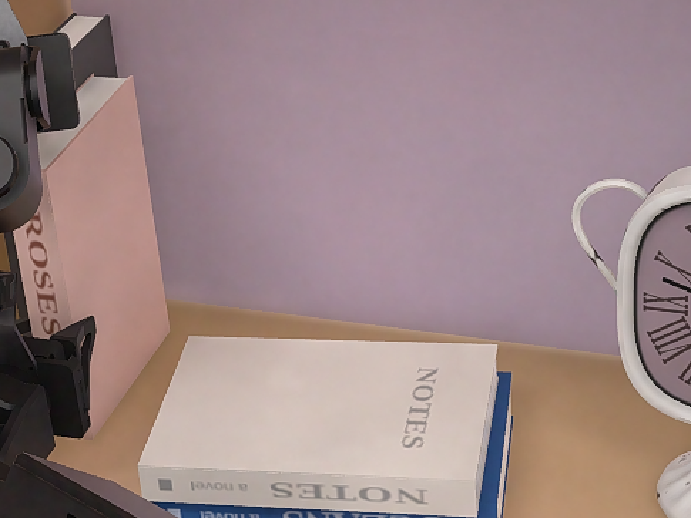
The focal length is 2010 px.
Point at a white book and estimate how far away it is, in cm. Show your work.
Location: (428, 400)
Opposite edges: (158, 415), (489, 431)
Size in the image = sqrt((489 - 158)**2 + (431 - 415)**2) = 331 px
Real size ~ 23.6 cm
Distance = focal length * real size / size in the image = 2010 * 23.6 / 331 = 143.3 cm
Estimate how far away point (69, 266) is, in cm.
148.3
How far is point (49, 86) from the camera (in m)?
1.38
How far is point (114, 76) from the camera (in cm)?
160.5
